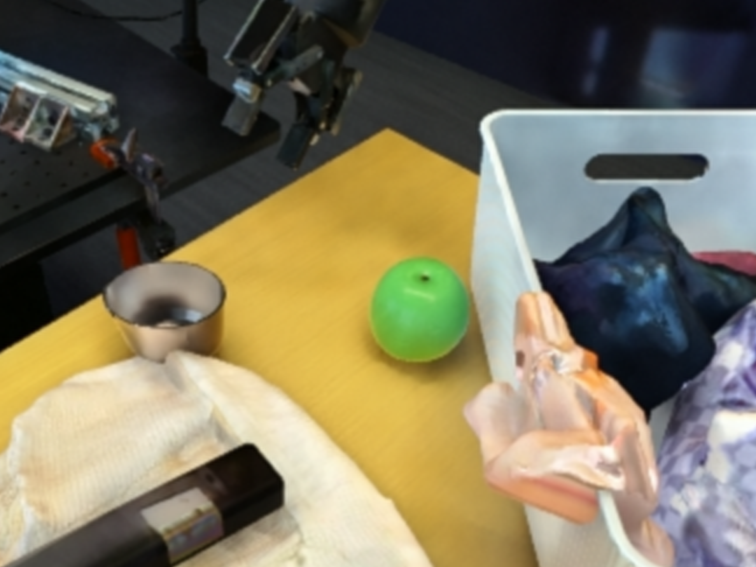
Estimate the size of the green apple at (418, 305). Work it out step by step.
Real size ≈ 8.0 cm
Edge pixels: (418, 257), (418, 361)
Size in the image = 361 - 257 = 104 px
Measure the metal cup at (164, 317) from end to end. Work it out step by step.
Real size ≈ 8.3 cm
Edge pixels: (164, 261), (164, 364)
Size in the image = 364 - 261 = 103 px
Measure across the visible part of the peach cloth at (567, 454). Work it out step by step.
Real size ≈ 7.9 cm
Edge pixels: (513, 499), (633, 401)
Size in the image = sqrt((633 - 513)^2 + (499 - 401)^2) = 155 px
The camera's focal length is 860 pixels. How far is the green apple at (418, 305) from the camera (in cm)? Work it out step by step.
Distance = focal length * real size / size in the image = 860 * 8.0 / 104 = 66.2 cm
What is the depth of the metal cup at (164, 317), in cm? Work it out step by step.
Distance = focal length * real size / size in the image = 860 * 8.3 / 103 = 69.3 cm
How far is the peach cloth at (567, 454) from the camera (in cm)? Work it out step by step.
Distance = focal length * real size / size in the image = 860 * 7.9 / 155 = 43.8 cm
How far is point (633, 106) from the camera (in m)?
2.21
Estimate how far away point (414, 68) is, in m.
2.52
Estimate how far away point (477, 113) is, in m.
2.34
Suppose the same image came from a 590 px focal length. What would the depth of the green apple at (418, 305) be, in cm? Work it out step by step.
Distance = focal length * real size / size in the image = 590 * 8.0 / 104 = 45.4 cm
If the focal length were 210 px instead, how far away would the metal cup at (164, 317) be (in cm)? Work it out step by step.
Distance = focal length * real size / size in the image = 210 * 8.3 / 103 = 16.9 cm
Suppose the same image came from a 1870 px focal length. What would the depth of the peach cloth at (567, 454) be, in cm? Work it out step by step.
Distance = focal length * real size / size in the image = 1870 * 7.9 / 155 = 95.3 cm
